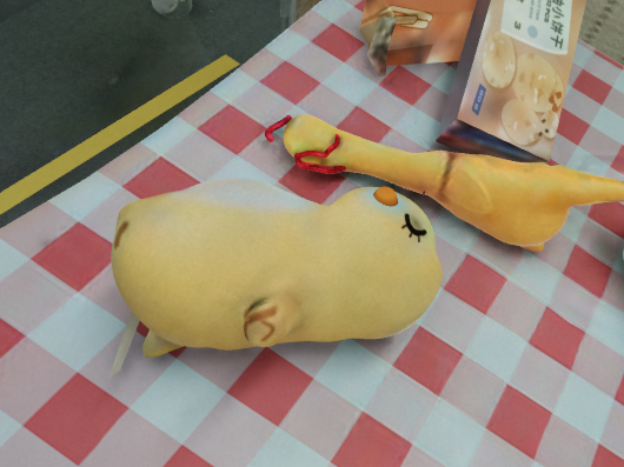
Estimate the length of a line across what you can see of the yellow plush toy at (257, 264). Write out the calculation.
Actual size ≈ 18.0 cm
Edges: (116, 285), (434, 238)
Size in the image = √((434 - 116)² + (285 - 238)²) = 321 px
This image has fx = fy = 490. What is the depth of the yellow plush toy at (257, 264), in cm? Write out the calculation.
Distance = focal length · actual size / size in the image = 490 · 18.0 / 321 = 27.5 cm
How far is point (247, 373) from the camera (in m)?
0.327
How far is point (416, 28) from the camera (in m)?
0.461
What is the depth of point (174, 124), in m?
0.401
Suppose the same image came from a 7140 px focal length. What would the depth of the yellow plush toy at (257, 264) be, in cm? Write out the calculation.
Distance = focal length · actual size / size in the image = 7140 · 18.0 / 321 = 400.4 cm
